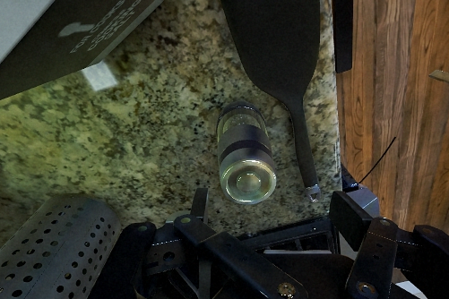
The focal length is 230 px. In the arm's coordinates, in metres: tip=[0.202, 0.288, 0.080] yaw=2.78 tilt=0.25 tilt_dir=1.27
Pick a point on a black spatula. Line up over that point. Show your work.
Black spatula: at (280, 64)
Where the gripper would land: (262, 174)
Error right in the picture: about 0.031 m
Error up in the picture: about 0.066 m
Picture right, in the arm's axes = (cos(yaw), sin(yaw)) = (cos(2.78), sin(2.78)) = (-0.935, 0.354)
Picture up, in the arm's axes = (-sin(yaw), cos(yaw)) = (-0.354, -0.935)
Move = error right * picture right + error up * picture up = 0.031 * (-0.935, 0.354) + 0.066 * (-0.354, -0.935) = (-0.052, -0.051) m
New position = tip + move = (0.202, 0.288) + (-0.052, -0.051) = (0.150, 0.237) m
Length of the move = sqrt((-0.052)^2 + (-0.051)^2) = 0.073 m
Already lined up (within 0.02 m)? 0.073 >= 0.02, so no
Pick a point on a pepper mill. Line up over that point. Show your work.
Pepper mill: at (234, 123)
Where the gripper would land: (262, 174)
Error right in the picture: about -0.023 m
Error up in the picture: about 0.019 m
Picture right, in the arm's axes = (cos(yaw), sin(yaw)) = (cos(2.78), sin(2.78)) = (-0.935, 0.354)
Picture up, in the arm's axes = (-sin(yaw), cos(yaw)) = (-0.354, -0.935)
Move = error right * picture right + error up * picture up = -0.023 * (-0.935, 0.354) + 0.019 * (-0.354, -0.935) = (0.015, -0.026) m
New position = tip + move = (0.202, 0.288) + (0.015, -0.026) = (0.217, 0.262) m
Length of the move = sqrt(0.015^2 + (-0.026)^2) = 0.030 m
Already lined up (within 0.02 m)? 0.030 >= 0.02, so no
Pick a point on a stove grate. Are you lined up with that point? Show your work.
Stove grate: at (266, 246)
Where the gripper would land: (262, 174)
Error right in the picture: about 0.057 m
Error up in the picture: about -0.262 m
Picture right, in the arm's axes = (cos(yaw), sin(yaw)) = (cos(2.78), sin(2.78)) = (-0.935, 0.354)
Picture up, in the arm's axes = (-sin(yaw), cos(yaw)) = (-0.354, -0.935)
Move = error right * picture right + error up * picture up = 0.057 * (-0.935, 0.354) + (-0.262) * (-0.354, -0.935) = (0.039, 0.265) m
New position = tip + move = (0.202, 0.288) + (0.039, 0.265) = (0.241, 0.553) m
Length of the move = sqrt(0.039^2 + 0.265^2) = 0.268 m
Lined up (within 0.02 m)? 0.268 >= 0.02, so no
